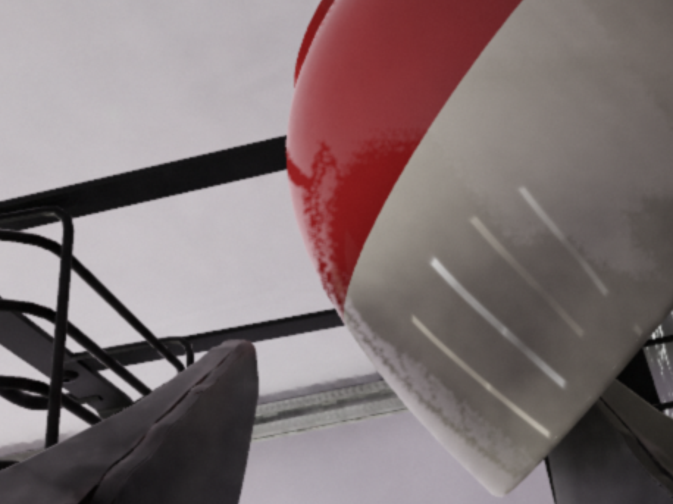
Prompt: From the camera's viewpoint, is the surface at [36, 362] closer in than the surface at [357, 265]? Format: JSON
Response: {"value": false}

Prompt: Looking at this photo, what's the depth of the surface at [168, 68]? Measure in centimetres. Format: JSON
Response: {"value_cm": 38.2}

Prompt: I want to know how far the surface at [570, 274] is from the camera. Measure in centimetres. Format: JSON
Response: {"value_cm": 9.5}

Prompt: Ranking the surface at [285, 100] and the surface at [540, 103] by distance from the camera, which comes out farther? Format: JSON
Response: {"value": "surface at [285, 100]"}

